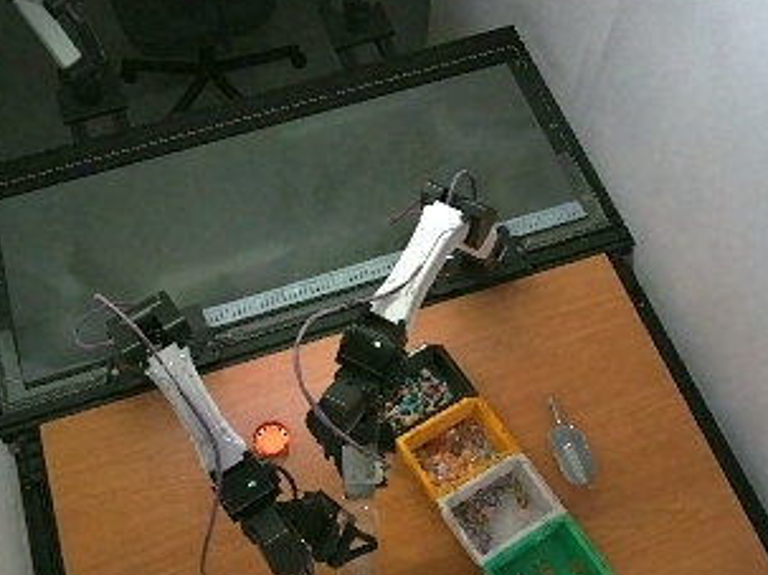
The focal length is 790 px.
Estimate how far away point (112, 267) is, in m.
1.539
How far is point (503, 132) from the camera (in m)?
1.642
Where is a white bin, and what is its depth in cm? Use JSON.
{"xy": [505, 520], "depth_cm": 131.0}
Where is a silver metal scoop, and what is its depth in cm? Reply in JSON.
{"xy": [569, 449], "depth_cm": 135.5}
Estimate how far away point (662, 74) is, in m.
1.278
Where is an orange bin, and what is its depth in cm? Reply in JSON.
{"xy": [500, 442], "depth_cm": 133.0}
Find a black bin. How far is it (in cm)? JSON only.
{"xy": [452, 371], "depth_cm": 137.2}
